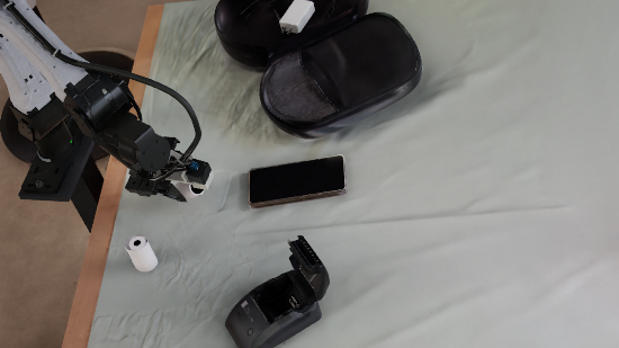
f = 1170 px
- farthest of the charger at (289, 20) and the label printer at (285, 297): charger
- 3D distance between the smartphone at (275, 192) and the label printer at (285, 297) (feet): 0.7
- the smartphone at (275, 192) maximum length (feet): 0.6
